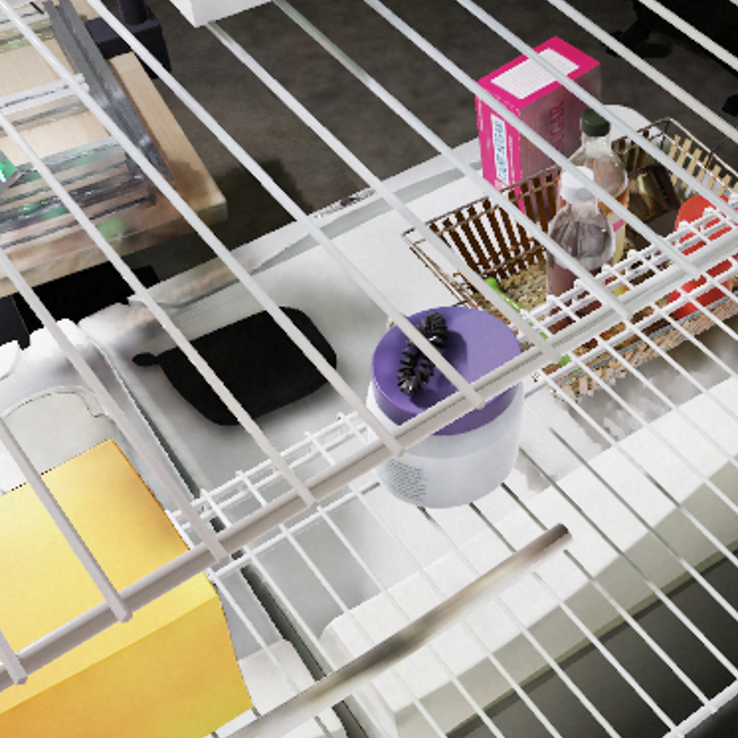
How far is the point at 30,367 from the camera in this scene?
1300 mm

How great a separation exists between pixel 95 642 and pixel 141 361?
2.399ft

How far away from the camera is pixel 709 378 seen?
120.0 centimetres

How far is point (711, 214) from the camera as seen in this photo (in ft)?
2.98

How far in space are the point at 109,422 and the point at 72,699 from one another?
673mm

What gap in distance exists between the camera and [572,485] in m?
1.01

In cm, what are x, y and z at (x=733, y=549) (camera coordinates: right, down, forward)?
(33.1, 16.3, 109.1)

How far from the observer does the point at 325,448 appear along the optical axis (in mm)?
817

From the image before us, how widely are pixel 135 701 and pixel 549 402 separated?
26.67 inches

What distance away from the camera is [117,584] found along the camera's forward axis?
0.58 metres

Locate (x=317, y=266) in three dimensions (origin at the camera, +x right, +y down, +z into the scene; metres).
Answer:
(-0.053, -0.109, 1.355)

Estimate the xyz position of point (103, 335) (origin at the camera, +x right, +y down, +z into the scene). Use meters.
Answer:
(-0.276, -0.033, 1.349)

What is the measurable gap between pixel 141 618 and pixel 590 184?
12.43 inches

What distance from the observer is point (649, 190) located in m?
1.26

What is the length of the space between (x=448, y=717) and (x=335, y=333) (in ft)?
1.50

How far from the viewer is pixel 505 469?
0.75 m

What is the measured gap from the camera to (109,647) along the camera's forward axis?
0.56 meters
